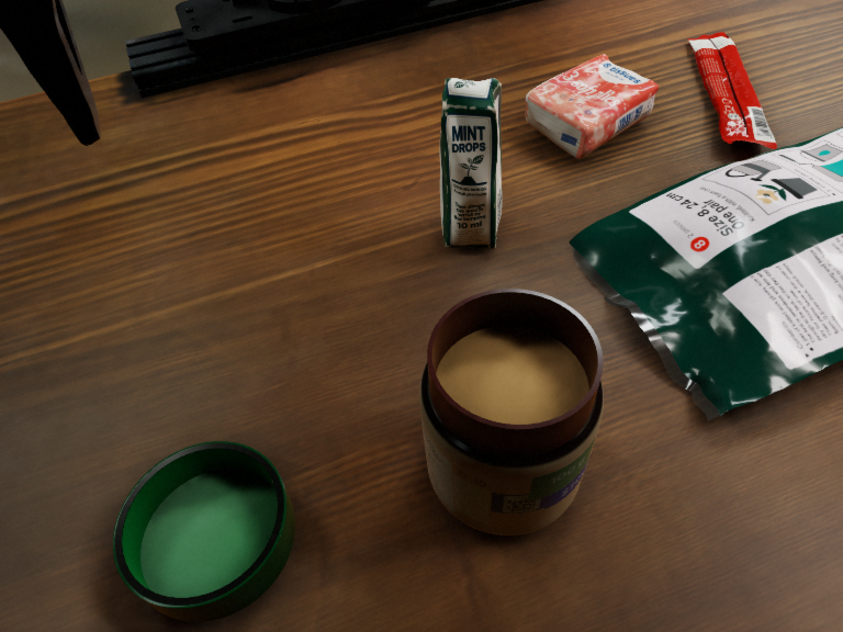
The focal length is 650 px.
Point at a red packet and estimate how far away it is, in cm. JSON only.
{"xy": [740, 99], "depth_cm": 43.4}
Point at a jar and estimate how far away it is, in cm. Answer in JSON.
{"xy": [515, 477], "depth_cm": 21.7}
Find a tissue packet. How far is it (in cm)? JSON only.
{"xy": [576, 115], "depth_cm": 40.2}
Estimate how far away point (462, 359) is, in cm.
24.2
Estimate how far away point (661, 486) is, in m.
0.27
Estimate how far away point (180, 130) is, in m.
0.47
